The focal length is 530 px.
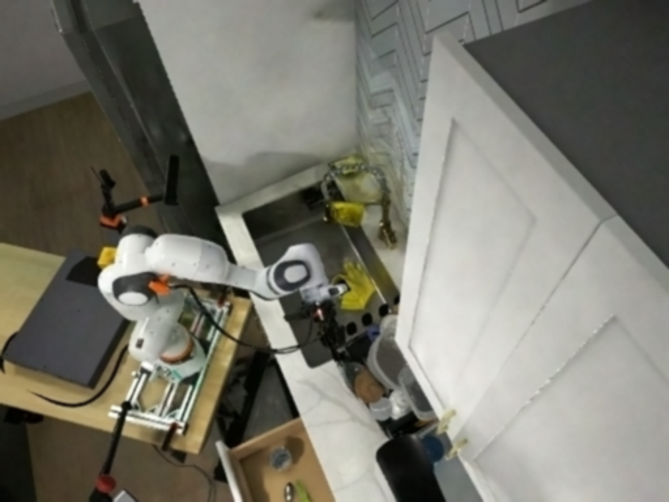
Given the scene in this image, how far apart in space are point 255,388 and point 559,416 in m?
1.980

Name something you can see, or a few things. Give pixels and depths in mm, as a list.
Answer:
- cabinet door (490, 283): 736 mm
- yellow rubber glove (363, 288): 2149 mm
- wooden coaster (370, 388): 1544 mm
- yellow cloth (353, 212): 1860 mm
- metal cup (280, 458): 1803 mm

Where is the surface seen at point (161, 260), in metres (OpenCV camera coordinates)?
(-0.426, 0.024, 1.304)

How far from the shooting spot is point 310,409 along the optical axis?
1676 mm

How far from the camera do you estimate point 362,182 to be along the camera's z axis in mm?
2132

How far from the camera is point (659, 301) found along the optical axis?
0.436 metres

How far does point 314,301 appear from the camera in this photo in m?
1.510

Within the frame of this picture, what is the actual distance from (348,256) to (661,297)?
181.8cm

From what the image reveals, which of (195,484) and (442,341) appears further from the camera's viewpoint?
(195,484)

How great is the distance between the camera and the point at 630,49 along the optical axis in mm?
606

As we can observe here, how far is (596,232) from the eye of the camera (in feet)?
1.561

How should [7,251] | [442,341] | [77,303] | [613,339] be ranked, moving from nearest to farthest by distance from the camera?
[613,339] < [442,341] < [77,303] < [7,251]

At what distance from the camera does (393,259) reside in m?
1.947

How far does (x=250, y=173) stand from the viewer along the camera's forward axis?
2.034 metres

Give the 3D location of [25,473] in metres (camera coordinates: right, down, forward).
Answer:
(-1.462, 1.054, 2.510)

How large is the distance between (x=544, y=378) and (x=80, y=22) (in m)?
1.457

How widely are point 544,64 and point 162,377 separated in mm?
1680

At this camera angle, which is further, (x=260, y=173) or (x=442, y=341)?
(x=260, y=173)
